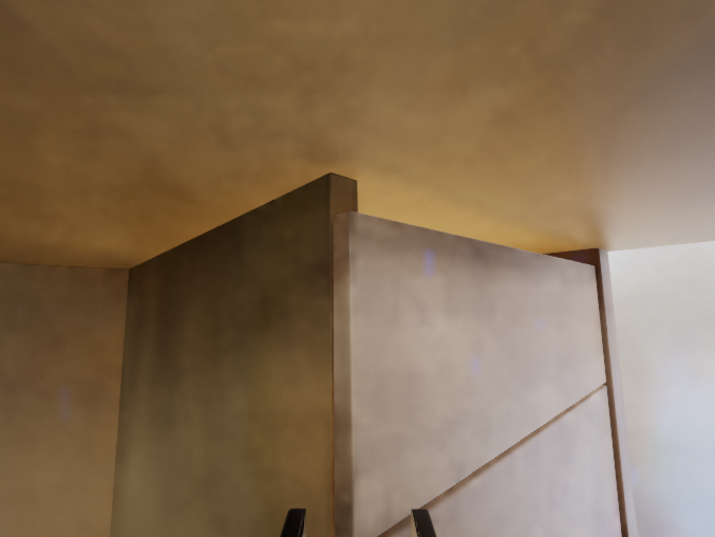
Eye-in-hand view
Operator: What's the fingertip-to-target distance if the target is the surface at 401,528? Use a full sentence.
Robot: The separation between the fingertips and the surface at 401,528 measures 3.1 cm.
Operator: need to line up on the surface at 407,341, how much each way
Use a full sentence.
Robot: To face the surface at 407,341 head-on, the hand should translate 2.4 cm right and 6.9 cm up.
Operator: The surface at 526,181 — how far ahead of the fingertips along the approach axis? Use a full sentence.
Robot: Looking down the gripper's axis, the fingertips are behind the surface at 526,181 by 3.3 cm.
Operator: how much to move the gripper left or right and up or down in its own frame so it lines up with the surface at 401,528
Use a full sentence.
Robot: The alignment correction needed for the surface at 401,528 in the gripper's frame is 1.9 cm right and 1.2 cm down.
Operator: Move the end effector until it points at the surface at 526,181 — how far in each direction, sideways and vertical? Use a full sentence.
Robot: Lining the jaws up with the surface at 526,181 requires a translation of 8.9 cm right and 15.2 cm up.
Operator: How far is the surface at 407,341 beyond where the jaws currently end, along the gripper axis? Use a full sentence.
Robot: The approach depth from the fingertips to the surface at 407,341 is about 2.8 cm.
